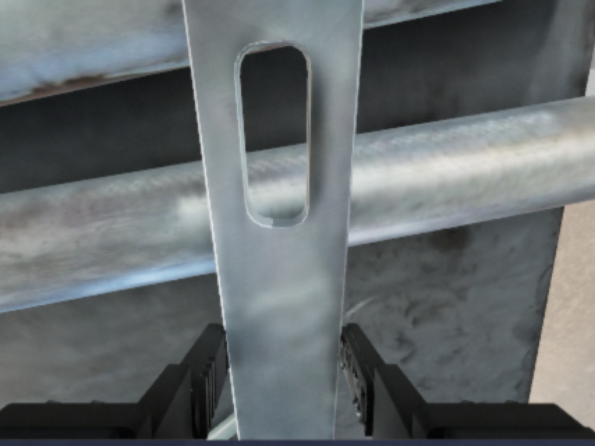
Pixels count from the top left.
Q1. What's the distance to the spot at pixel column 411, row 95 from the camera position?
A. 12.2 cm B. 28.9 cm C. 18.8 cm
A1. C

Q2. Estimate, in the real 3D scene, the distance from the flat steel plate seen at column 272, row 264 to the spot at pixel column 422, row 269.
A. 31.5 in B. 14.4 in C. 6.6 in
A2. C

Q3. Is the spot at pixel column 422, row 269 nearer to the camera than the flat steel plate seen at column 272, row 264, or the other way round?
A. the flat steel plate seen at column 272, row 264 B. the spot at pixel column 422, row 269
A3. A

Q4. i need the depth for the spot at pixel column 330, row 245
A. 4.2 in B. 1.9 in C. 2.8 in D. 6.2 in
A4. A

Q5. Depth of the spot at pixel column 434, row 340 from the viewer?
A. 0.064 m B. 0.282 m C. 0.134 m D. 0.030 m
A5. B

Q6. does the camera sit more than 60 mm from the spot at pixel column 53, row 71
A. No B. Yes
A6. B

